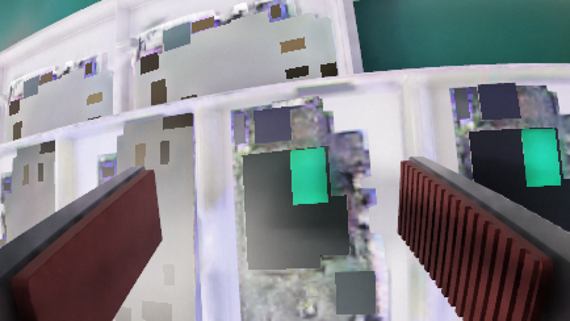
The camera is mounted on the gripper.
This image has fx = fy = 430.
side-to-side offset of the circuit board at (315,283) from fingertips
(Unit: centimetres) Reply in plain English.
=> Seen from the wrist camera, the circuit board at (315,283) is offset from the fingertips by 1.3cm to the right.
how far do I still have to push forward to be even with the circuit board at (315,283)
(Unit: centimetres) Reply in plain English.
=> The along-axis distance from the fingertips to the circuit board at (315,283) works out to 1.4cm.
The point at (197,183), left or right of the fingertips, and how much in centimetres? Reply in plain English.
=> To line the gripper up with the point at (197,183), it needs to move 3.0cm to the left.
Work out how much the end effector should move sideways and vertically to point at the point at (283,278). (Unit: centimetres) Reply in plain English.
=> The horizontal and vertical correction to target the point at (283,278) is 0.2cm to the right and 3.6cm down.
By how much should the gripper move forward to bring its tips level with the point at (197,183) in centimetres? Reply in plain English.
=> In the gripper's forward direction, the gap from the tips to the point at (197,183) measures 3.5cm.
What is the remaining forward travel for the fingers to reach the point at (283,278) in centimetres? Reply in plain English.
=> Moving straight along its axis, the tool tip reaches the level of the point at (283,278) after 1.9cm.
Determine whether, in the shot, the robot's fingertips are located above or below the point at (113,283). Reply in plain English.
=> The robot's fingertips appear above the point at (113,283) in the shot.
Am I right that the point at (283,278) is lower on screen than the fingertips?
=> Yes.
